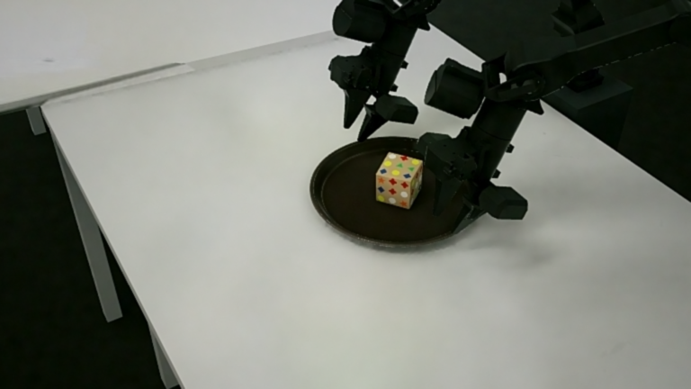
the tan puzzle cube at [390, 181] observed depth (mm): 1158
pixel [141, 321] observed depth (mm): 1995
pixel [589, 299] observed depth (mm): 1040
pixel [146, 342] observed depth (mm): 1942
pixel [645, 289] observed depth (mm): 1054
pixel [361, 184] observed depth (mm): 1229
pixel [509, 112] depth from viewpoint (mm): 995
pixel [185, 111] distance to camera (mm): 1399
